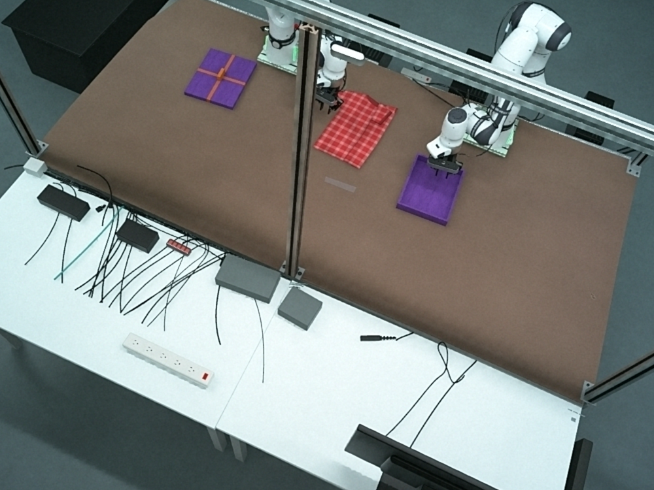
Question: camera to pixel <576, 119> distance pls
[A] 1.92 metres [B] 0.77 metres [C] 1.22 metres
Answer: [C] 1.22 metres

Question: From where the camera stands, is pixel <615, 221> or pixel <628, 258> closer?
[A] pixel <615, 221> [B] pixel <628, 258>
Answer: [A] pixel <615, 221>

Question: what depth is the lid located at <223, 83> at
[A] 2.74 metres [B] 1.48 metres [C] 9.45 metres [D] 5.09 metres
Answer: [A] 2.74 metres

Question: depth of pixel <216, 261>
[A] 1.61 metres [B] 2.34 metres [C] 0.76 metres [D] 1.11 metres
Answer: [B] 2.34 metres

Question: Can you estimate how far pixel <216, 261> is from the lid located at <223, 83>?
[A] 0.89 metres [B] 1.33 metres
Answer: [A] 0.89 metres

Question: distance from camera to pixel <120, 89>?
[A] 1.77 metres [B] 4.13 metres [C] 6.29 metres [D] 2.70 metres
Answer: [D] 2.70 metres

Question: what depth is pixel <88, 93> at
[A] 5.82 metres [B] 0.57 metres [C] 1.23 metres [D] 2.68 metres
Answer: [D] 2.68 metres

